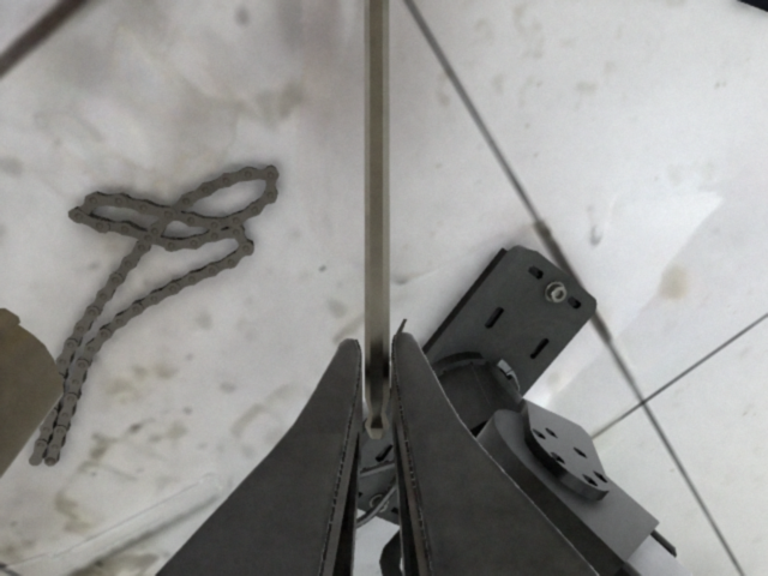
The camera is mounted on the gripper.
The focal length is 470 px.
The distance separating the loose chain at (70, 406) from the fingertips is 24.4 centimeters.
